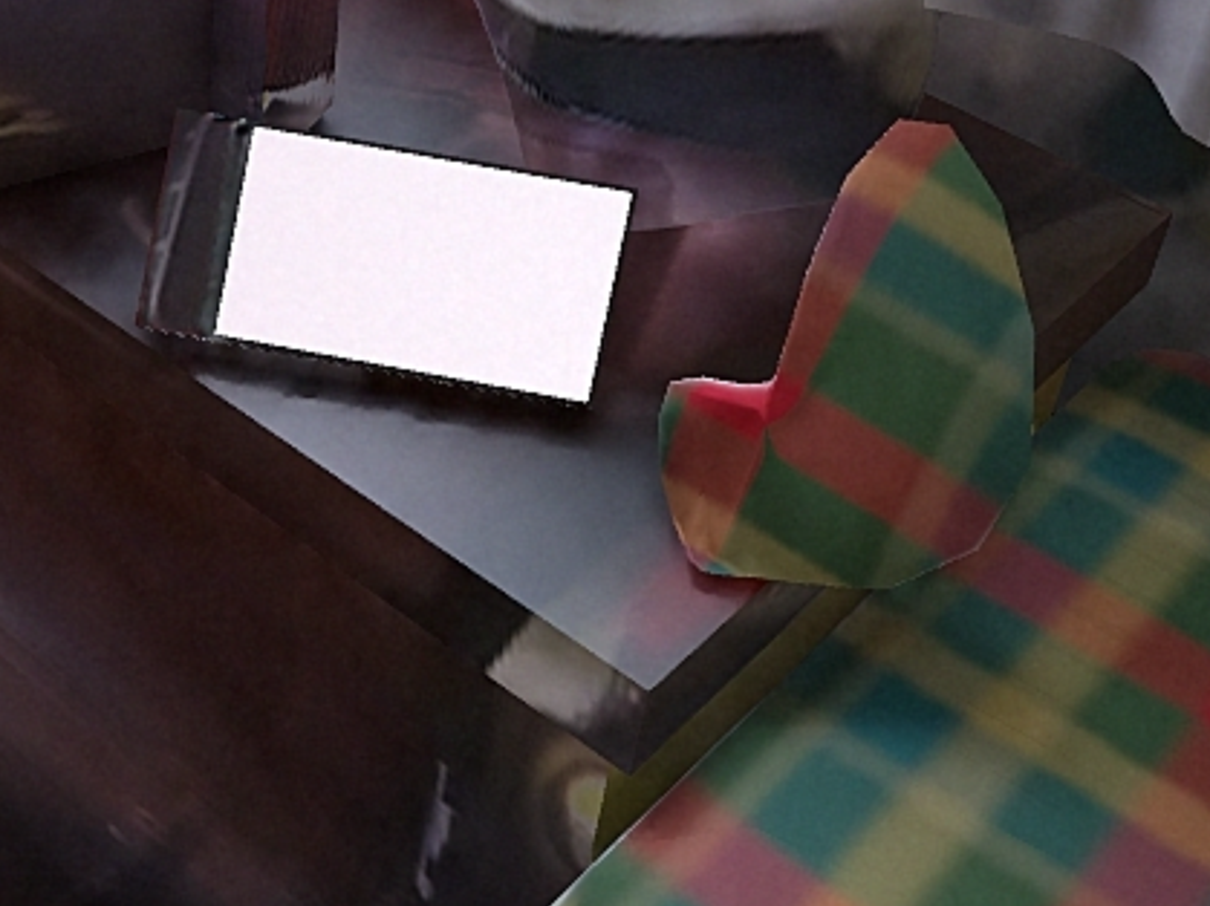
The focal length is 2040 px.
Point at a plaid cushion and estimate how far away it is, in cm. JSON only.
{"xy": [931, 419], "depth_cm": 58.8}
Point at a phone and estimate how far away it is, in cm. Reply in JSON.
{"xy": [553, 266], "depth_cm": 64.8}
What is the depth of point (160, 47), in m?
0.719
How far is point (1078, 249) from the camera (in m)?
0.770
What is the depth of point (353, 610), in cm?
68.0
